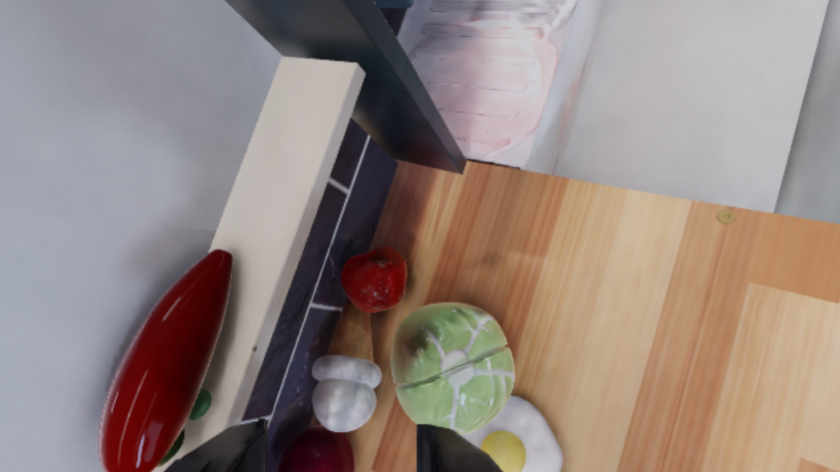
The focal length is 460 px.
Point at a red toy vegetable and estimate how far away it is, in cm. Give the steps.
Location: (366, 276)
Opposite edges: (345, 291), (407, 269)
Size in pixels = sqrt((407 - 345)^2 + (291 - 269)^2) = 66 px
Actual size ≈ 3.9 cm
Depth = focal length * actual size / size in pixels = 460 * 3.9 / 66 = 27.2 cm
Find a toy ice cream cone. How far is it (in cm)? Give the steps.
Location: (352, 342)
Opposite edges: (313, 365), (376, 365)
Size in pixels = 376 - 313 = 63 px
Actual size ≈ 3.6 cm
Depth = focal length * actual size / size in pixels = 460 * 3.6 / 63 = 26.3 cm
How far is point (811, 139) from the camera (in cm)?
29.5
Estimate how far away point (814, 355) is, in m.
0.200
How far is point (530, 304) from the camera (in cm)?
25.5
